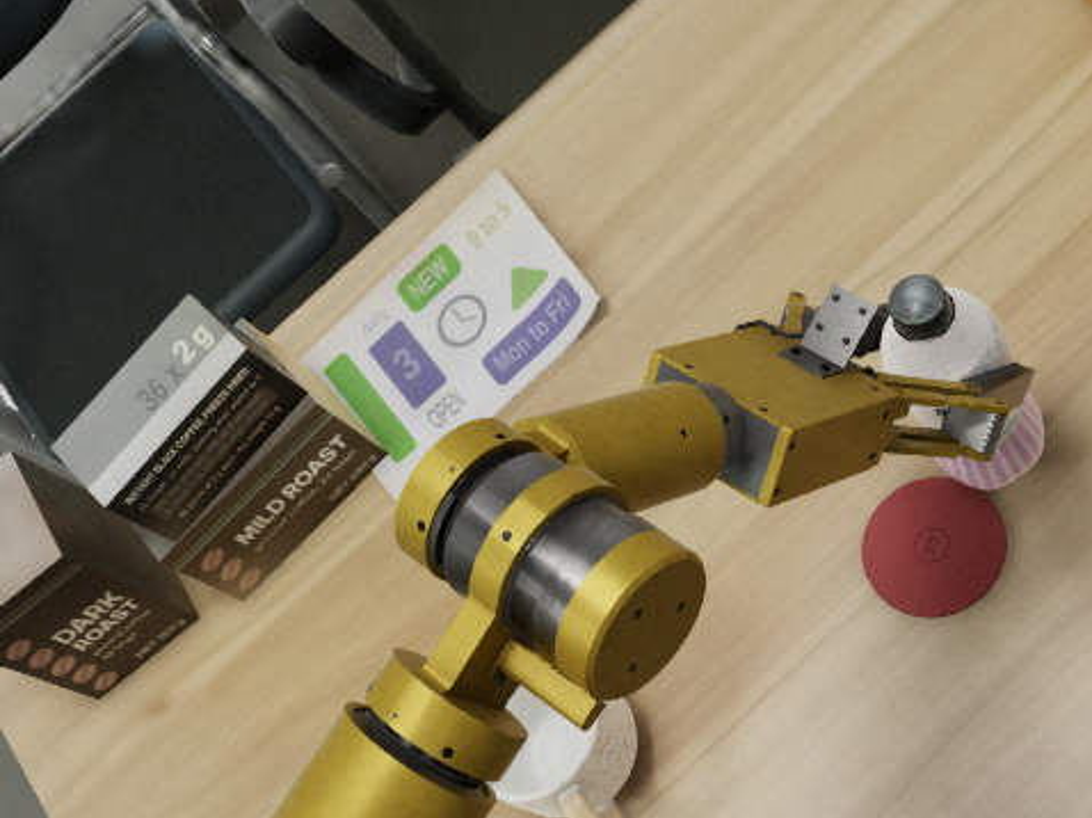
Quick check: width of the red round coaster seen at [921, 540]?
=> 3.6 inches
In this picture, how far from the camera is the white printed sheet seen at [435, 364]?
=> 48.9 inches
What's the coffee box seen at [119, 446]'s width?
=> 3.9 inches
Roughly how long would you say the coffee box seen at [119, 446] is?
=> 5.5 inches
